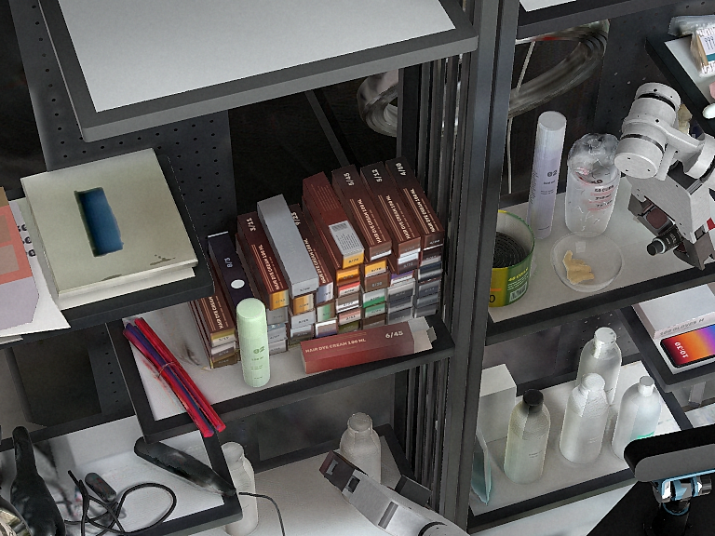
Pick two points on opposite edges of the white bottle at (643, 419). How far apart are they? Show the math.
Real size ~ 8.2 cm
Endpoints: (618, 414), (658, 422)
Size in pixels = sqrt((658 - 618)**2 + (422 - 414)**2) = 41 px
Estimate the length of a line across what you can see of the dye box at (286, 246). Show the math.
Real size ~ 5.4 cm
Endpoints: (273, 252), (303, 240)
Size in pixels = sqrt((303 - 273)**2 + (252 - 240)**2) = 32 px
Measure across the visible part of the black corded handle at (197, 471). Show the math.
Real size ~ 21.1 cm
Endpoints: (135, 442), (236, 490)
Size in pixels = sqrt((236 - 135)**2 + (490 - 442)**2) = 112 px
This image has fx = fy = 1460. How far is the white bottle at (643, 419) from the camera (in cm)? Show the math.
Depth = focal length * real size / size in pixels = 1460 * 8.2 / 41 = 292.0 cm
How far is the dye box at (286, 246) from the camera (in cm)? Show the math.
Depth = focal length * real size / size in pixels = 1460 * 5.4 / 32 = 246.4 cm
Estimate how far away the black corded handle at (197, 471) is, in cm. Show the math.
Depth = focal length * real size / size in pixels = 1460 * 21.1 / 112 = 275.1 cm
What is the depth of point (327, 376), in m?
2.443
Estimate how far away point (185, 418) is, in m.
2.388
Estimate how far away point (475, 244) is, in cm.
229.5
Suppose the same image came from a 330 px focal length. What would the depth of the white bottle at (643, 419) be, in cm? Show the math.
Depth = focal length * real size / size in pixels = 330 * 8.2 / 41 = 66.0 cm
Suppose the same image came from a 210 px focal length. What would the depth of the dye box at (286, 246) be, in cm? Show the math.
Depth = focal length * real size / size in pixels = 210 * 5.4 / 32 = 35.4 cm
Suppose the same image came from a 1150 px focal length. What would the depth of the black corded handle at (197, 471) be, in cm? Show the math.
Depth = focal length * real size / size in pixels = 1150 * 21.1 / 112 = 216.7 cm
